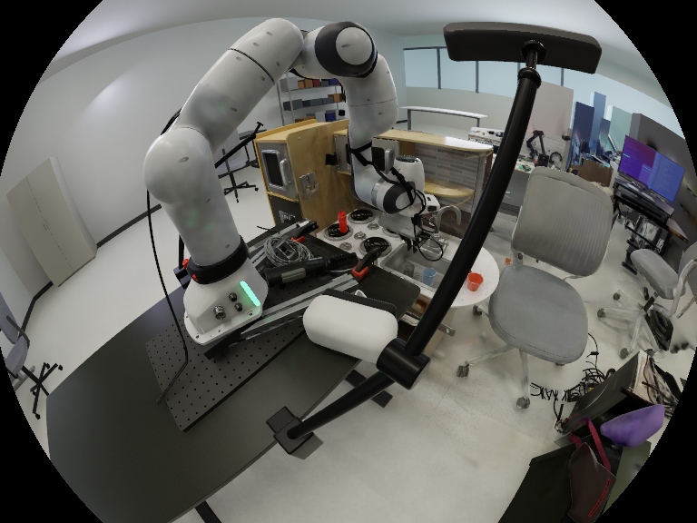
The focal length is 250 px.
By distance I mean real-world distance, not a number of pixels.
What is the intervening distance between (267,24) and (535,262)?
2.165 metres

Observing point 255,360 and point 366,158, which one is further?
point 366,158

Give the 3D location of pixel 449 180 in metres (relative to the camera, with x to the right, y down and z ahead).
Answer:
(0.389, -0.312, 0.860)

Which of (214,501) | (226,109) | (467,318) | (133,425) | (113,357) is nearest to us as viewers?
(226,109)

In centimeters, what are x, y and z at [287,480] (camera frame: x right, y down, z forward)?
(-25.8, 92.3, 72.8)

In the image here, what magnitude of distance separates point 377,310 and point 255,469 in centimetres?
99.5

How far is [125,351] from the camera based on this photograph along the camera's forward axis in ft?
1.568

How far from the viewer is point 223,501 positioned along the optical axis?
611 millimetres

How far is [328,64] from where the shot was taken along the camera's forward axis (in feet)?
0.998

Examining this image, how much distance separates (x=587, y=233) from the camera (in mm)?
691

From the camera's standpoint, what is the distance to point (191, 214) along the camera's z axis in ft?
1.077

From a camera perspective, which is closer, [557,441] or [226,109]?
[226,109]

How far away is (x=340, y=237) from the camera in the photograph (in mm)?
1050

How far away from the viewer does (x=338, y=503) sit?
0.648 metres

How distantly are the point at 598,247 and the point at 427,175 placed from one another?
2.697 ft

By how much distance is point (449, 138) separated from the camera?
75.8 cm

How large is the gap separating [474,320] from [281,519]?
1427 millimetres
